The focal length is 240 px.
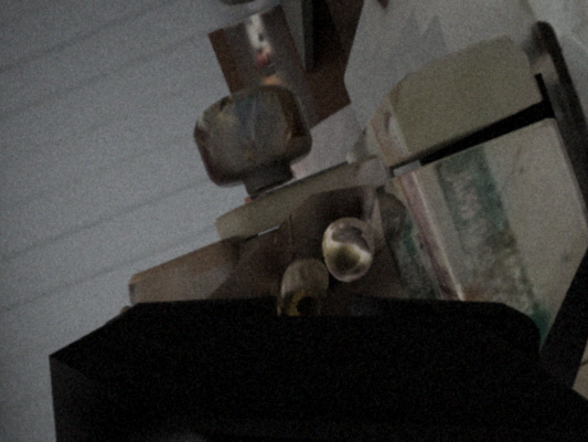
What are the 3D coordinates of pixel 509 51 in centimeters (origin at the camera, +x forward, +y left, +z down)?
(13.9, -13.4, -10.5)

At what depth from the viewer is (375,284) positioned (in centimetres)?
17.2

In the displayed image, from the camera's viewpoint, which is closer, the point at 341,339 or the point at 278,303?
the point at 341,339

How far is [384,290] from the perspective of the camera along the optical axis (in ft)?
0.57

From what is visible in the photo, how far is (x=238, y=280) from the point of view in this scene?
0.505ft

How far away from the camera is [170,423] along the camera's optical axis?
0.105 feet

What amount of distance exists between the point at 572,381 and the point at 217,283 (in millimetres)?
192

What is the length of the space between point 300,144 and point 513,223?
150 mm

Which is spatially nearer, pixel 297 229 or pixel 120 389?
pixel 120 389

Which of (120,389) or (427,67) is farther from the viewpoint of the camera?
(427,67)

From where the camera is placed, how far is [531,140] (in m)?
0.14

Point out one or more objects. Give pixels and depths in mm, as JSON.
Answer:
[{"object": "handwheel", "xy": [243, 147], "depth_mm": 167}, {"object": "dark grey strip", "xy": [576, 323], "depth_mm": 91}]

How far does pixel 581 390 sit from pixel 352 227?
0.19 m

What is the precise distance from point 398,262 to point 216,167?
5.97 inches

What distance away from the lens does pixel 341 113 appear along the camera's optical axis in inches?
28.97

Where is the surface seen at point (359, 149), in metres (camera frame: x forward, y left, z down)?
(0.243, -0.069, -0.074)

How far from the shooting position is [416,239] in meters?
0.17

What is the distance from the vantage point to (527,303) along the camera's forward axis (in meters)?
0.14
